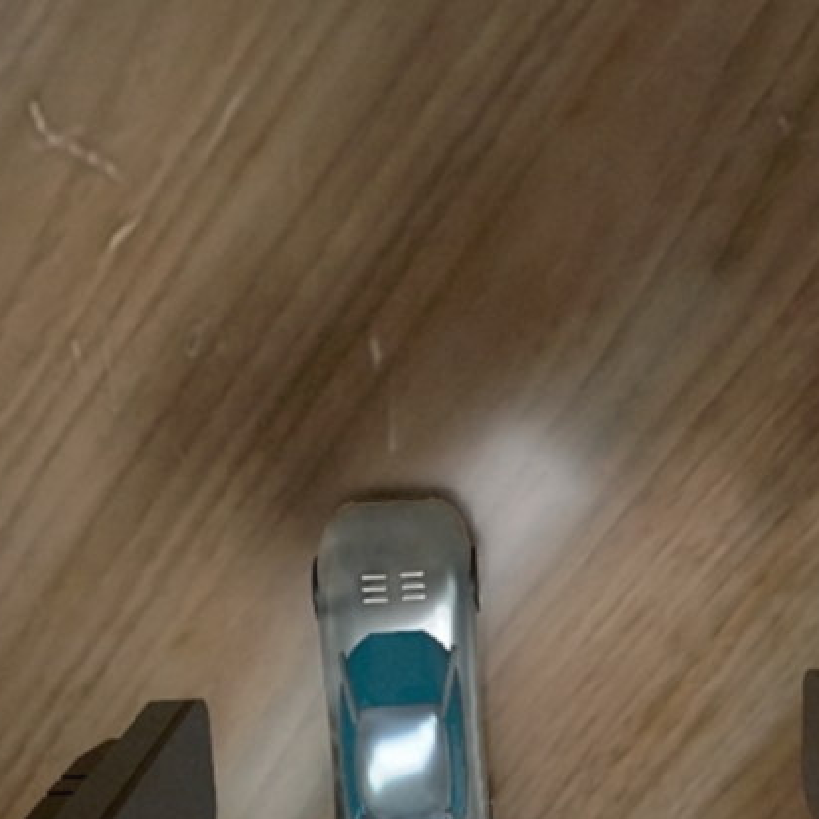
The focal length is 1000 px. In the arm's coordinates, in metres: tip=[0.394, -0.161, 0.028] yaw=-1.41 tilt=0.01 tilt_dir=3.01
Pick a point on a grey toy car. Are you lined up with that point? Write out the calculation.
Grey toy car: at (378, 566)
Going straight down, the gripper lands at: (503, 600)
Error right in the image: about -0.024 m
Error up in the image: about 0.012 m
Image right, in the arm's axes = (cos(yaw), sin(yaw)) = (cos(-1.41), sin(-1.41)) = (0.160, -0.987)
Image up, in the arm's axes = (-sin(yaw), cos(yaw)) = (0.987, 0.160)
Move = error right * image right + error up * image up = -0.024 * (0.160, -0.987) + 0.012 * (0.987, 0.160) = (0.008, 0.026) m
New position = tip + move = (0.394, -0.161) + (0.008, 0.026) = (0.402, -0.135) m
Distance to move = sqrt(0.008^2 + 0.026^2) = 0.027 m
Lined up (within 0.02 m)? 0.027 >= 0.02, so no
